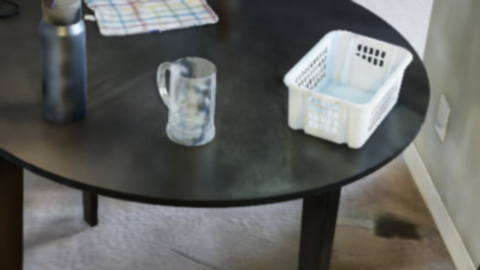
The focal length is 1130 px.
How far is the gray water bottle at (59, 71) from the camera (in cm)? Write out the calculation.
Real size ≈ 8.7 cm
Edges: (40, 72), (86, 71)
Size in pixels = √((86 - 40)² + (72 - 71)²) = 46 px
Depth = focal length × real size / size in pixels = 1130 × 8.7 / 46 = 213.7 cm
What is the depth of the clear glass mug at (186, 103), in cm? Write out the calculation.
Real size ≈ 17.3 cm
Edges: (186, 57), (186, 145)
Size in pixels = 145 - 57 = 88 px
Depth = focal length × real size / size in pixels = 1130 × 17.3 / 88 = 222.1 cm
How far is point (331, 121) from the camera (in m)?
2.270
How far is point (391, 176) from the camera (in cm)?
360.1
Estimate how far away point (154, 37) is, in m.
2.578
